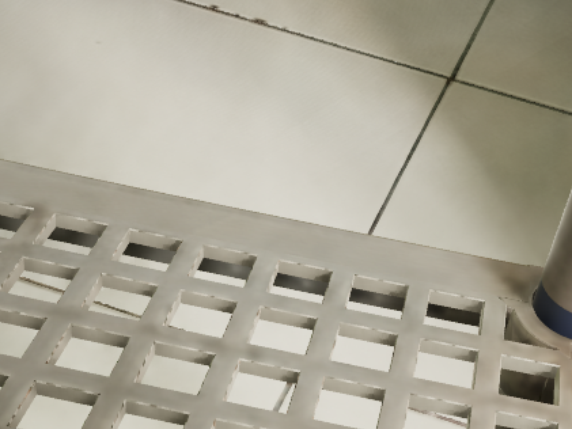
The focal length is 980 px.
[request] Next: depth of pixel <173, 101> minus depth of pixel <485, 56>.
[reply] -133 millimeters
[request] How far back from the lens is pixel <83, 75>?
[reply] 812 millimeters
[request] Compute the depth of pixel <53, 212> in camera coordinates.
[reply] 265 millimeters
